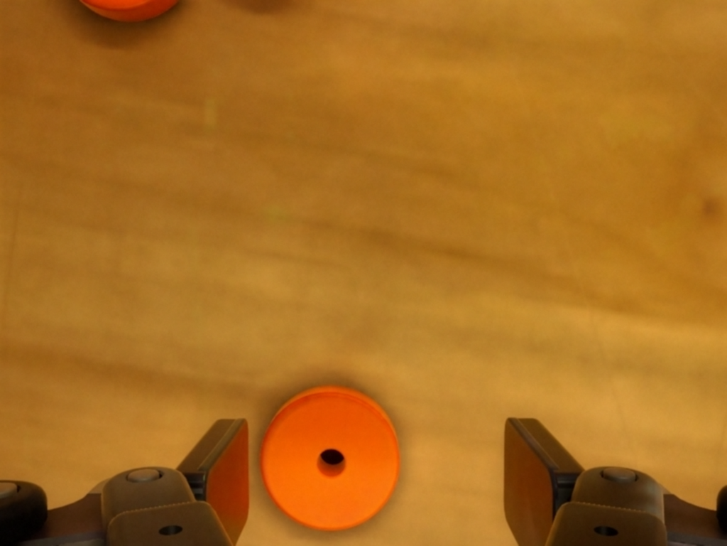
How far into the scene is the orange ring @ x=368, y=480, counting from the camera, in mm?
181 mm
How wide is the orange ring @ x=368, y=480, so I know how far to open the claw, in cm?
3.7 cm
